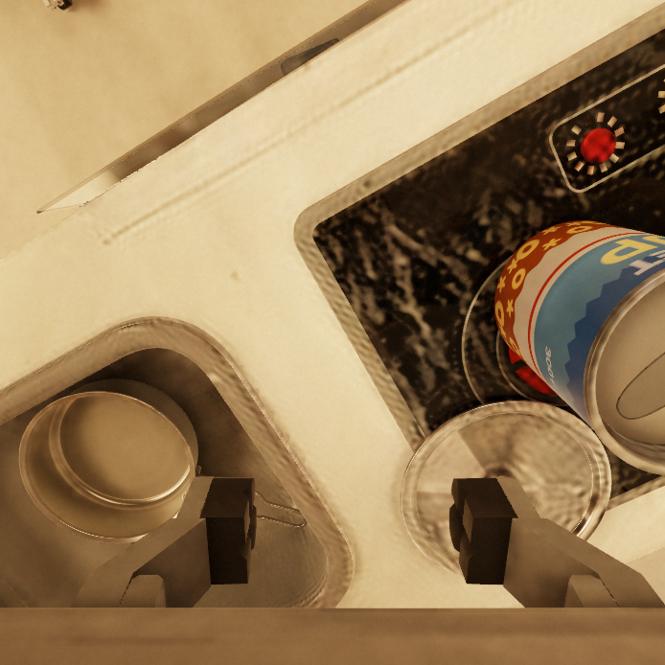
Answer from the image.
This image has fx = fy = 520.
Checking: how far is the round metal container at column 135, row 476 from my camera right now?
Maybe 316 millimeters.
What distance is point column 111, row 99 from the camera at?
I'd say 807 millimeters.
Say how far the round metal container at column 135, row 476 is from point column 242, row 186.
About 203 millimeters.
